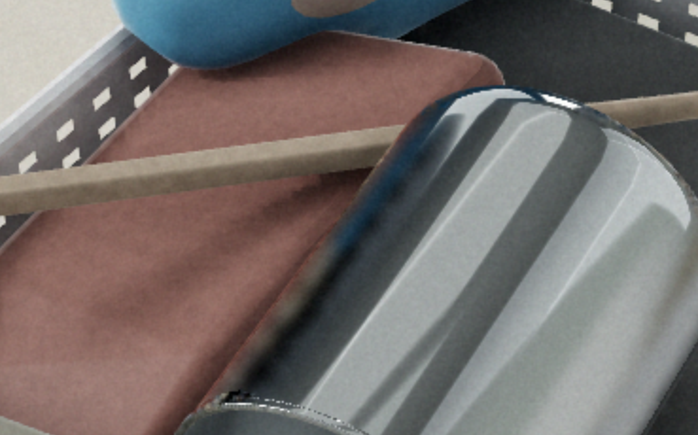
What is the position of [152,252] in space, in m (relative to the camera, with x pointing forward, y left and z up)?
(0.478, 0.035, -0.006)

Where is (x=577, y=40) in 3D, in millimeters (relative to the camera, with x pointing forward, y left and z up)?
(542, -46, 36)

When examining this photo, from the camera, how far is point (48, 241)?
1.607 ft

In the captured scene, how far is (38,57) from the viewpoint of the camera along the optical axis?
0.672 meters

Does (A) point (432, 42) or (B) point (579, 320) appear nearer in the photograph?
(B) point (579, 320)

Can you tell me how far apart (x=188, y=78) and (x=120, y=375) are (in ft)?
0.261

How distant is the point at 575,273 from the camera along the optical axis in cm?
42.3

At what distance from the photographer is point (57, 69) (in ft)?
2.195

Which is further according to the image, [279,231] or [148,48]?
[148,48]

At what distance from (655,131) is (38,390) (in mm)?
136

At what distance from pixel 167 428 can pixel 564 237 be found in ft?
0.251

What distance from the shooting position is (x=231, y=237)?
47.5 cm

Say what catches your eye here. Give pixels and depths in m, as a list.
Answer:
- wooden chopstick (19, 191): 0.465 m

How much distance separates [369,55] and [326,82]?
1.0 cm

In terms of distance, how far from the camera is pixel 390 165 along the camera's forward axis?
1.462 feet

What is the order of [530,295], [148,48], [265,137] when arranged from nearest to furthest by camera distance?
[530,295] < [265,137] < [148,48]

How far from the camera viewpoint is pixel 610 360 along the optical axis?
42.3cm

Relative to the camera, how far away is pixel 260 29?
1.672ft
